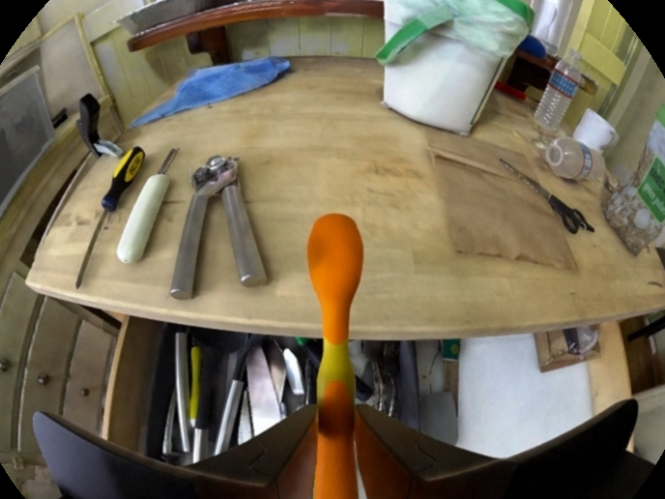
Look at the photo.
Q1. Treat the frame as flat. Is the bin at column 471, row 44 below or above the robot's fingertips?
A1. Above

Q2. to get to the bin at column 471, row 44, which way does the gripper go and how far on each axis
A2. Right: 15.7 cm / up: 30.4 cm / forward: 8.7 cm

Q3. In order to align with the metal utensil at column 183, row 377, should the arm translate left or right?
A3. Left

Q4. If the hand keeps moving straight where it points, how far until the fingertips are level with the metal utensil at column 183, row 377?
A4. 21.4 cm

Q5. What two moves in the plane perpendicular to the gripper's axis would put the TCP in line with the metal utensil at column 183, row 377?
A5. Left: 19.2 cm / down: 8.0 cm

